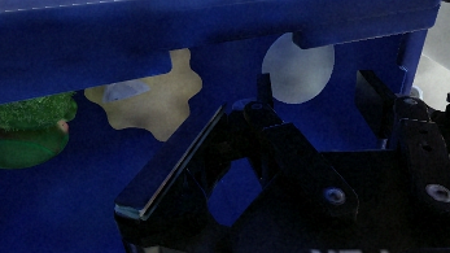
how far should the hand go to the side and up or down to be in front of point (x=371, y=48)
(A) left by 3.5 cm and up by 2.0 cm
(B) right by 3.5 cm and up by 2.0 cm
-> (B) right by 3.5 cm and up by 2.0 cm
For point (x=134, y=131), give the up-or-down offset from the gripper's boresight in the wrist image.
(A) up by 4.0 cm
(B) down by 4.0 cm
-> (B) down by 4.0 cm
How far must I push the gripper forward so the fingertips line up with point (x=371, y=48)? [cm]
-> 0.9 cm
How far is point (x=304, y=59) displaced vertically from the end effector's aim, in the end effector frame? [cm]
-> Up by 1.4 cm
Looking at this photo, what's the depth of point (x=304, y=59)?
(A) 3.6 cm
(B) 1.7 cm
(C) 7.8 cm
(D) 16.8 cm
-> (D) 16.8 cm
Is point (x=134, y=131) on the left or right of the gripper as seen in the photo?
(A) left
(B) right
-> (A) left
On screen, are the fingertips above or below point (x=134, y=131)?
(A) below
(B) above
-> (B) above
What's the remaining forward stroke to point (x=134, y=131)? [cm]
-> 0.9 cm
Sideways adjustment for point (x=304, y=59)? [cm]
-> Left by 0.5 cm
